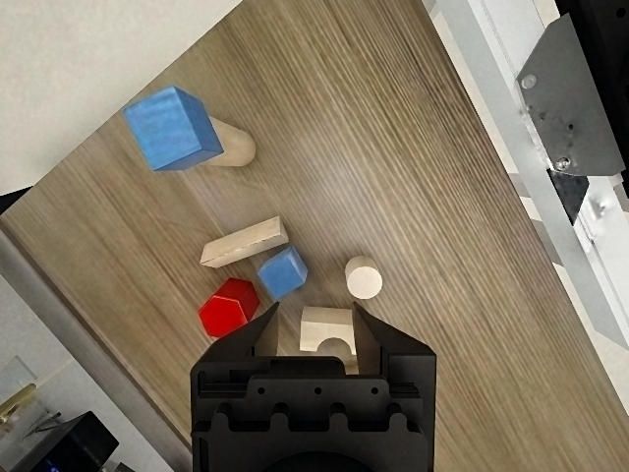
depth reading for the wooden block near (328, 325) ... 248 millimetres
measured depth of pixel (360, 333) ... 169 millimetres
3D distance between the wooden cylinder near (361, 275) and the blue cube near (294, 273) ... 54 millimetres
3D distance between the red hexagonal prism near (221, 313) and the wooden block near (328, 325) ... 90 millimetres
direct distance the wooden triangular prism near (262, 240)–pixel (233, 131) ... 87 millimetres
farther item, pixel (215, 471) vs the wooden cylinder near (361, 275) ... the wooden cylinder near (361, 275)
